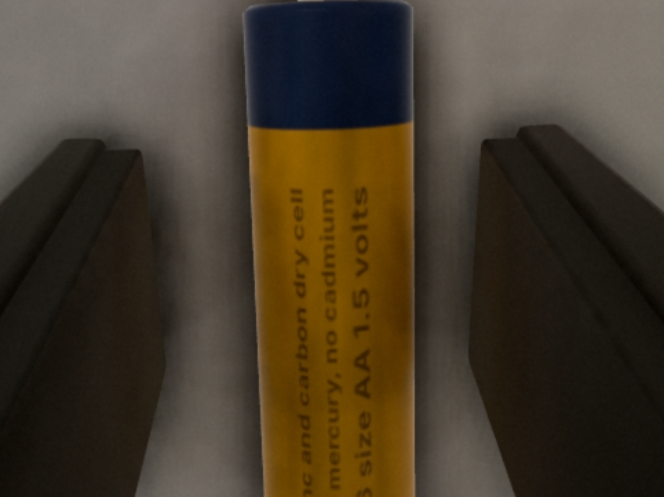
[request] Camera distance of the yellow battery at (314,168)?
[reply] 6.5 centimeters
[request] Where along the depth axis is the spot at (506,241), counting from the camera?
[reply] 6.3 centimeters
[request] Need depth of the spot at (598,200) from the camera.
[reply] 5.6 centimeters
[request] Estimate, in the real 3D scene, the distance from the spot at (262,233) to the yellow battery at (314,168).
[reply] 0.8 centimeters
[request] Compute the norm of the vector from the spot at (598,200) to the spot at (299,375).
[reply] 2.8 centimeters
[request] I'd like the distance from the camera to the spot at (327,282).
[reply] 6.7 centimeters
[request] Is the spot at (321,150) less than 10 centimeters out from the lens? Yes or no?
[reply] Yes
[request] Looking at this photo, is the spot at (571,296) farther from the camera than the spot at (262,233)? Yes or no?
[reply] No
